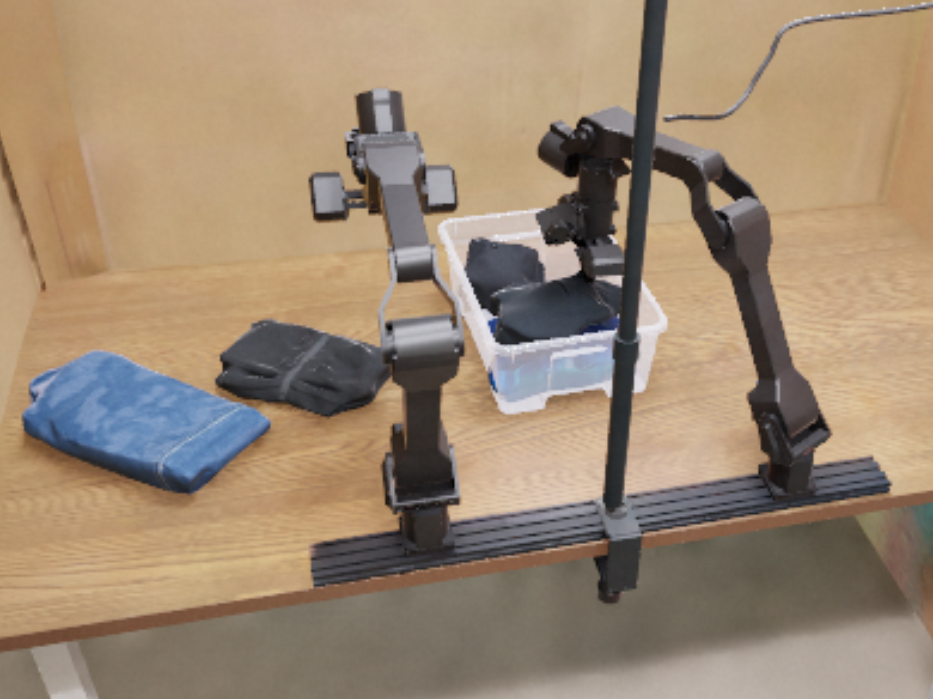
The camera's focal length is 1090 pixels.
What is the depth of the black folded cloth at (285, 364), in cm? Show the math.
True span ≈ 24.1 cm
Edges: (225, 351), (382, 387)
Apparent span = √((382 − 225)² + (387 − 351)²) = 161 px
Distance = focal length × true span / apparent span = 1090 × 24.1 / 161 = 163.2 cm
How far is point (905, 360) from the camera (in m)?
1.80
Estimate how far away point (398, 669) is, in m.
2.18
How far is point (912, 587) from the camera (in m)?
2.37
